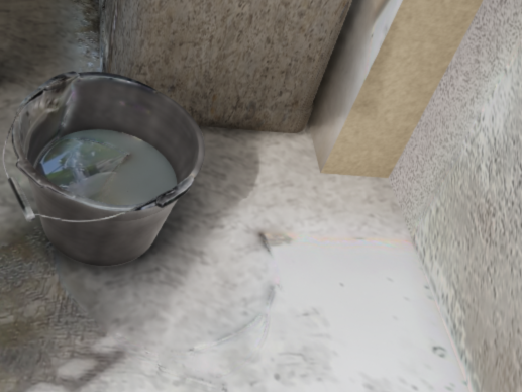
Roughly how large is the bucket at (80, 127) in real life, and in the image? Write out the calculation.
Real size ≈ 28.0 cm
Edges: (18, 108), (169, 212)
Size in pixels = √((169 − 18)² + (212 − 108)²) = 183 px
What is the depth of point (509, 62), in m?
1.21
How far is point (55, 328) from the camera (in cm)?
116.1
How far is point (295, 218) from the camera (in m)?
1.45
